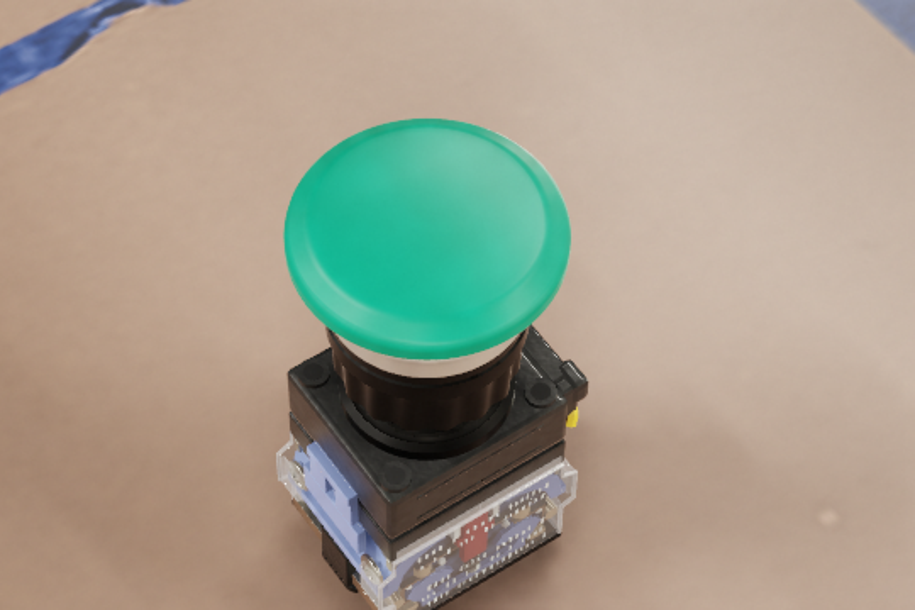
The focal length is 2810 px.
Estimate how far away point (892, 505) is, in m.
0.437
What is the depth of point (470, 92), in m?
0.493
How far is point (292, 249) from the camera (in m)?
0.372
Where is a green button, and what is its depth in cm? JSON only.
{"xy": [422, 504], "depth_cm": 40.0}
